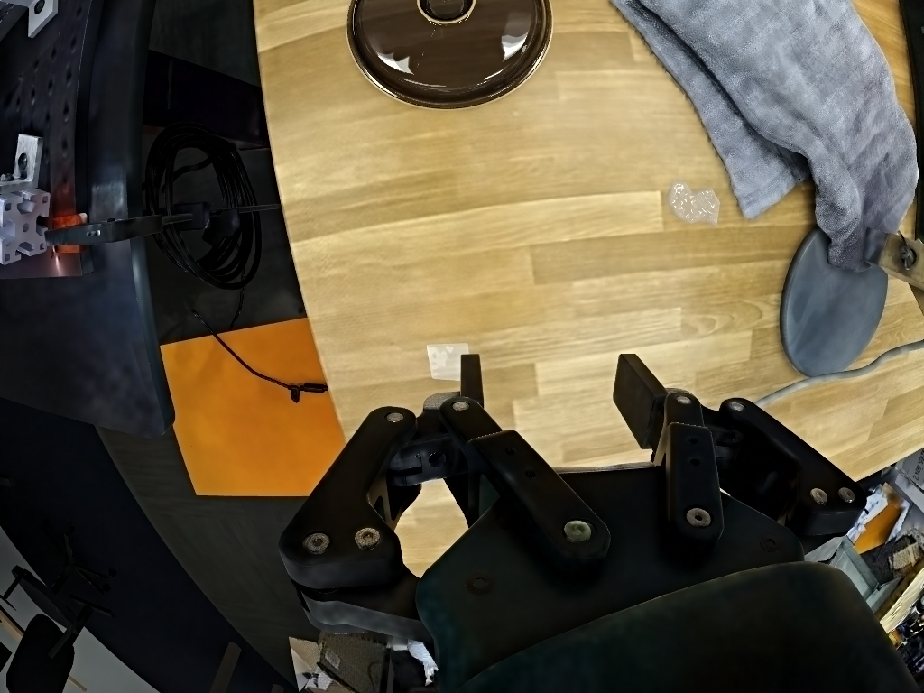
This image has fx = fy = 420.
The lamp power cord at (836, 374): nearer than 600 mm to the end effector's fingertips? Yes.
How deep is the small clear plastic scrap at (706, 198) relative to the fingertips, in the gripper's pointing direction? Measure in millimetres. 107 mm.
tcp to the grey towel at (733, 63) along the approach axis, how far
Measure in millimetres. 92 mm.
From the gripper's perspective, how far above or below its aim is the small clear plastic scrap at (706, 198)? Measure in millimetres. Up by 73 mm.
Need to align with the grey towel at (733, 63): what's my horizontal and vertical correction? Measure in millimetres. Right by 137 mm; up by 168 mm.
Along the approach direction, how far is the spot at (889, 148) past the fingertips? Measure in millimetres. 104 mm.
